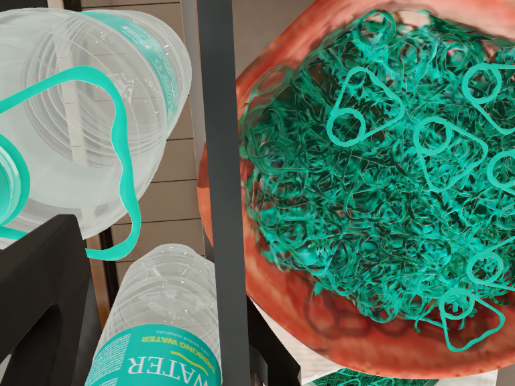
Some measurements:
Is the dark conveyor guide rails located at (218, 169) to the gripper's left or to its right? Left, as far as I can tell.
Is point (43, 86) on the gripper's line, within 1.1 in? No
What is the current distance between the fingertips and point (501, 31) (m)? 0.408 m from the fingertips.
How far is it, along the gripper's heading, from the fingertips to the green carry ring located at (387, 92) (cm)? That'd be 33.6 cm.
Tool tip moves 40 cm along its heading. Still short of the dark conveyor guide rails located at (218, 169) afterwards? No
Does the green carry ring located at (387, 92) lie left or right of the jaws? Right for the green carry ring located at (387, 92).
